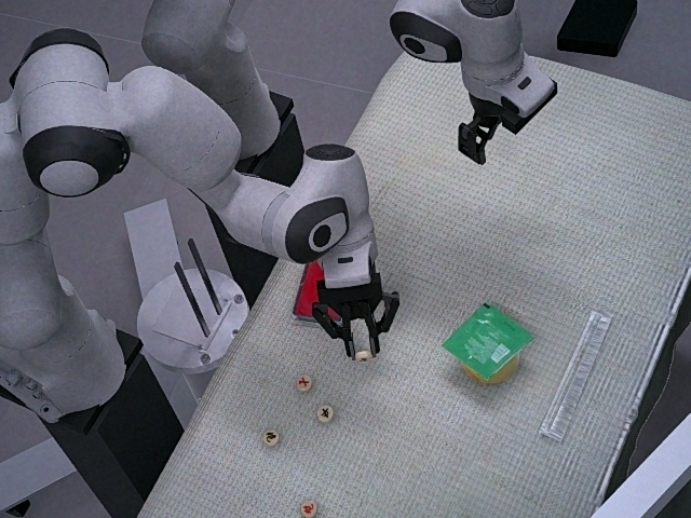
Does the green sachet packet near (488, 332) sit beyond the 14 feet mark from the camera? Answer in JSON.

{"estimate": false}

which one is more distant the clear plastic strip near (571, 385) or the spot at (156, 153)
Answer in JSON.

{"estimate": "clear plastic strip near (571, 385)"}

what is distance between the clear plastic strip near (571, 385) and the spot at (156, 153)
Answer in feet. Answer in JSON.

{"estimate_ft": 2.5}

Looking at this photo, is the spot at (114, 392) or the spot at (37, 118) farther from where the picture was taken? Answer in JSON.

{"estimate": "spot at (114, 392)"}

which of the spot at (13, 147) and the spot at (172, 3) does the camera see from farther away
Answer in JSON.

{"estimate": "spot at (172, 3)"}

